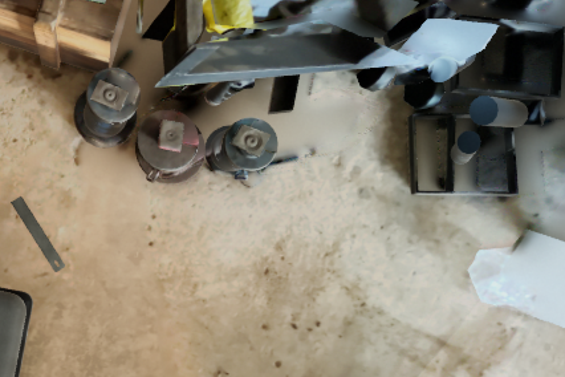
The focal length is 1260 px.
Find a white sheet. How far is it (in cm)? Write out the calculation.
Position in the image: (505, 276)
Edge pixels: (525, 313), (550, 237)
Apparent size = √((550 - 525)² + (313 - 237)²) = 80 px
True size ≈ 18.5 cm
Depth = focal length × true size / apparent size = 1260 × 18.5 / 80 = 291.4 cm
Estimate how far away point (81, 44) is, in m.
2.58
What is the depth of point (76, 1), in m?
2.47
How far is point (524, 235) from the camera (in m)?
2.94
